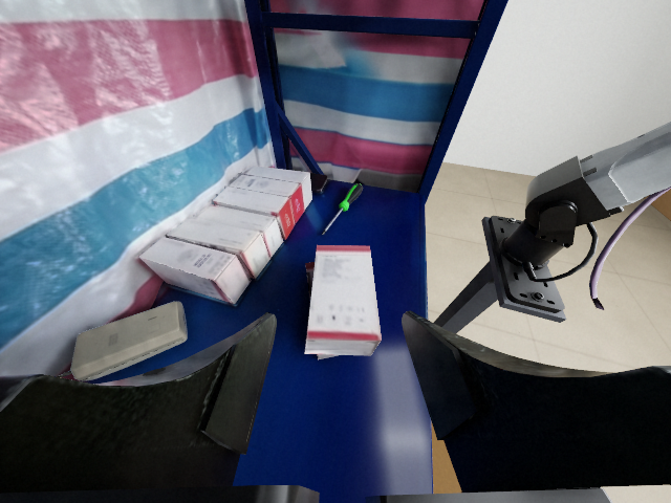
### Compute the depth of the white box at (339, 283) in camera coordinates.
It's about 24.1 centimeters away.

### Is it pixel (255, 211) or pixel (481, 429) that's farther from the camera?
Farther: pixel (255, 211)

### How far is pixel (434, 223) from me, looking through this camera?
Estimated at 154.3 centimeters.

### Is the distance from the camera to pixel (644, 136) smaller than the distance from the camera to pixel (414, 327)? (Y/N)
N

